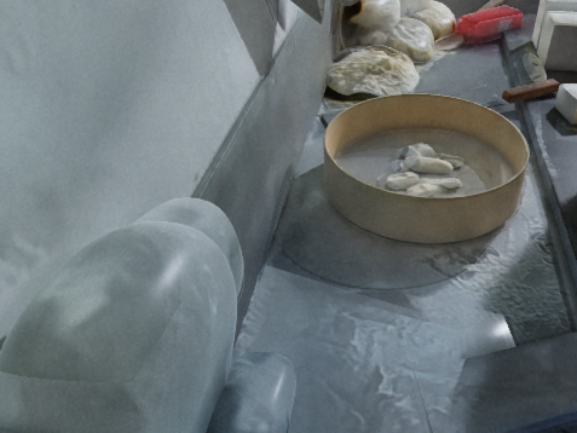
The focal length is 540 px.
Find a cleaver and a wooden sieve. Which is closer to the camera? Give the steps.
Cleaver: at (514, 396), depth: about 52.3 cm
Wooden sieve: at (353, 131), depth: about 89.2 cm
Compare the depths: 52.3 < 89.2
Closer: cleaver
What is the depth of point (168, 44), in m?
0.392
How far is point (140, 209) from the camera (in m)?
0.370
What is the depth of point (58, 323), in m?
0.208
